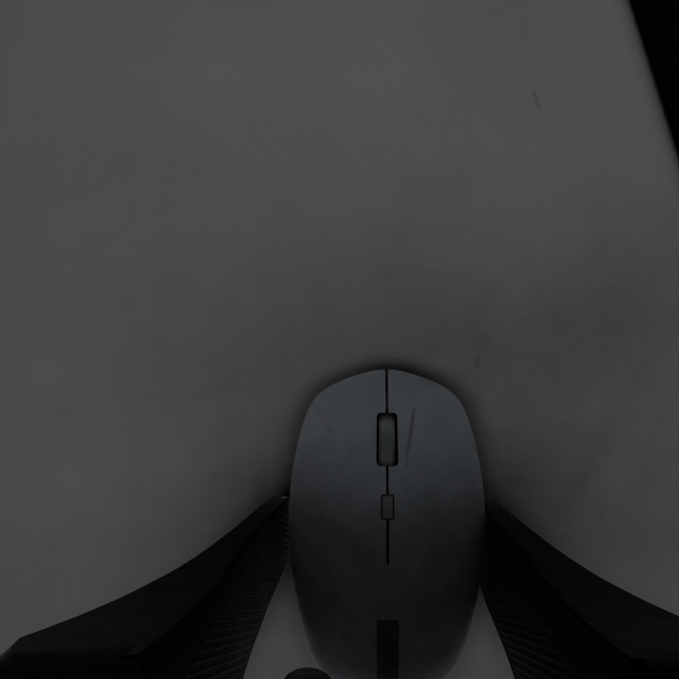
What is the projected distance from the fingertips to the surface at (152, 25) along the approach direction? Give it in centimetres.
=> 5.4
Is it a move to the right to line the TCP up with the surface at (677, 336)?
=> yep
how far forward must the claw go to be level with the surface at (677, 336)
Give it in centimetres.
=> 2.0
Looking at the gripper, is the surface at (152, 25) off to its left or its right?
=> left
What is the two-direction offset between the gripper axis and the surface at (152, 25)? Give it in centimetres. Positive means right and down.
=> (-9.5, -18.9)
